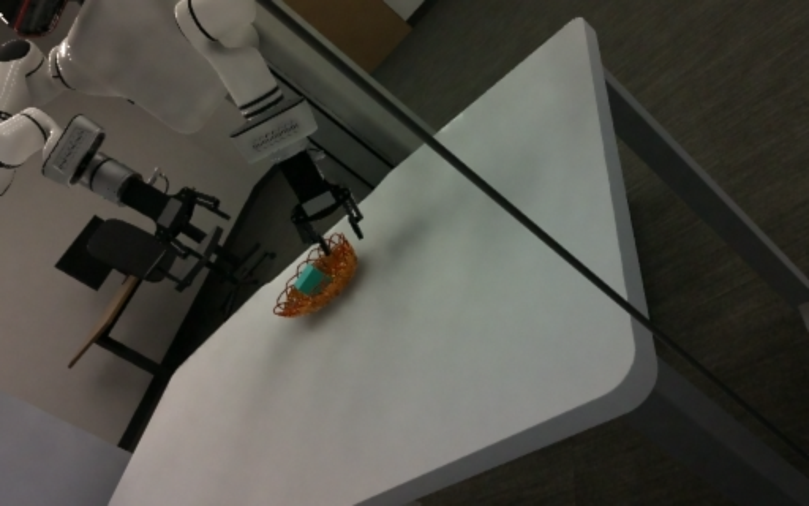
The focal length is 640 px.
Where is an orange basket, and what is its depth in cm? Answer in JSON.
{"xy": [323, 298], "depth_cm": 89.1}
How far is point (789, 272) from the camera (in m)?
0.96
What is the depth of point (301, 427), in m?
0.75
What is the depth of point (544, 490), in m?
1.41
